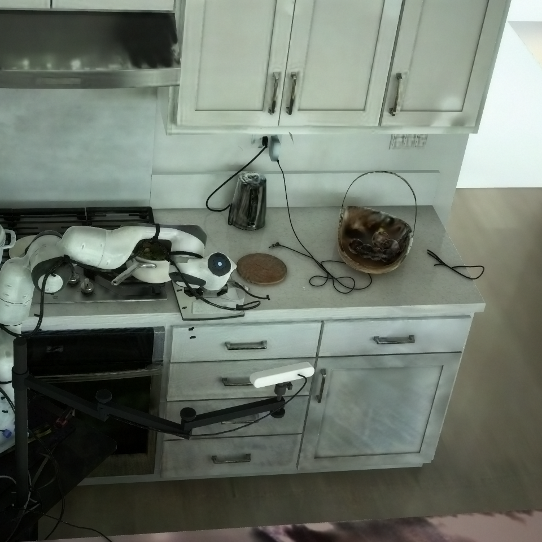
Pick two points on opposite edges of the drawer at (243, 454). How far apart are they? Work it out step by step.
True size ≈ 53.1 cm
Edges: (161, 458), (298, 452)
Size in the image = √((298 − 161)² + (458 − 452)²) = 137 px
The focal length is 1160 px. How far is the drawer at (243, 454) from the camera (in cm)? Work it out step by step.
Depth = focal length × true size / size in the image = 1160 × 53.1 / 137 = 449.6 cm
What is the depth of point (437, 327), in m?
4.180
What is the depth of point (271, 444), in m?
4.408
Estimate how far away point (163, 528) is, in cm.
438.3
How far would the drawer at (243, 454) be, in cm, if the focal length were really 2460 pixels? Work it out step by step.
Depth = focal length × true size / size in the image = 2460 × 53.1 / 137 = 953.5 cm
